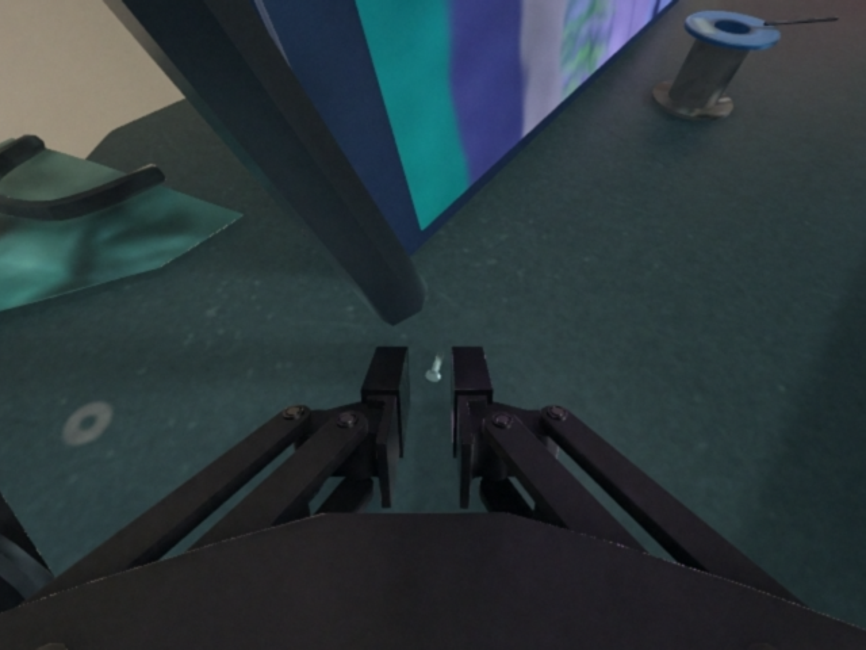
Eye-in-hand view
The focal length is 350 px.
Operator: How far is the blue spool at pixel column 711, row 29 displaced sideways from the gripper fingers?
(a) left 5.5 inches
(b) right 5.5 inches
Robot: (b)
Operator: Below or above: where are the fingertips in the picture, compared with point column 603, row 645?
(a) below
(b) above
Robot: (b)
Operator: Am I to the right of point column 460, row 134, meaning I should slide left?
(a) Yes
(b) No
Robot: (b)
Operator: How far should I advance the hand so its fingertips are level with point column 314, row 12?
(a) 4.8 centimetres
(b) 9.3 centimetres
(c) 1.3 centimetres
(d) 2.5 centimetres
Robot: (d)
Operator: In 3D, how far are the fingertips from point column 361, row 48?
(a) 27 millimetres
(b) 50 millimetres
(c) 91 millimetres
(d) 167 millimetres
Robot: (c)
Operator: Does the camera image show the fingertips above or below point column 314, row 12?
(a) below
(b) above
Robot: (a)
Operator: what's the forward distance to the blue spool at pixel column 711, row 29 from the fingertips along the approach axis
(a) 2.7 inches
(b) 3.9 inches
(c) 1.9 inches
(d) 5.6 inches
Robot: (d)
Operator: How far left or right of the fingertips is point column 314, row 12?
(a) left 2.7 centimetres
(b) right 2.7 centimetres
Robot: (a)
